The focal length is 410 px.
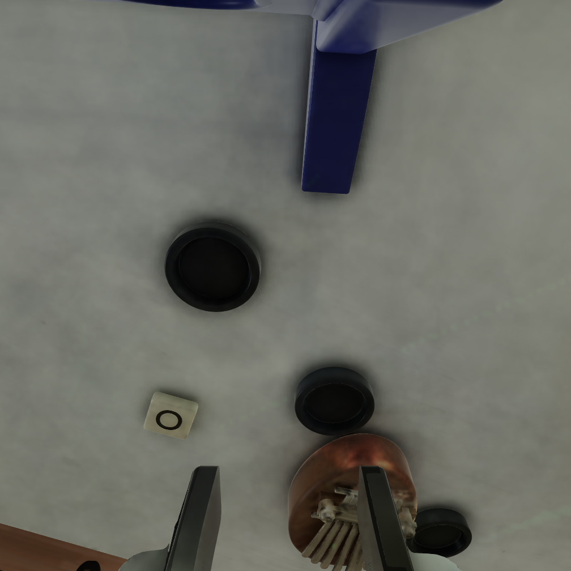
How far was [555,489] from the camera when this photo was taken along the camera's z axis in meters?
0.199

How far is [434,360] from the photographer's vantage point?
0.162 meters

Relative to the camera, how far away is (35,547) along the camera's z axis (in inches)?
53.53

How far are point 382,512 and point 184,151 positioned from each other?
0.379ft

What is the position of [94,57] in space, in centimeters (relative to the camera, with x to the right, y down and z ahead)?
(-5.3, -6.3, 11.1)

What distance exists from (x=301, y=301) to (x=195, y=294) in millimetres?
37

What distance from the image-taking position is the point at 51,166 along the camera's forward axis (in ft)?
0.416

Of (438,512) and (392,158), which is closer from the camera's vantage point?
(392,158)

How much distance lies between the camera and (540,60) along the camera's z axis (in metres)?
0.109

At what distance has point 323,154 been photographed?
0.366 feet

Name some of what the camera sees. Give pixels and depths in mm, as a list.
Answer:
- black round cap [336,387]: 164 mm

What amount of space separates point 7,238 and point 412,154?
0.136m

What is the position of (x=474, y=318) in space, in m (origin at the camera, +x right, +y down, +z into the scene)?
(0.069, 0.012, 0.152)

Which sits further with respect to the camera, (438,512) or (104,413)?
(438,512)

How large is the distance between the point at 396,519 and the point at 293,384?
68 mm

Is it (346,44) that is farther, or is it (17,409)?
(17,409)

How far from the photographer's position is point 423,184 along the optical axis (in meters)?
0.127

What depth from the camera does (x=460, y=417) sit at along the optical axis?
0.580ft
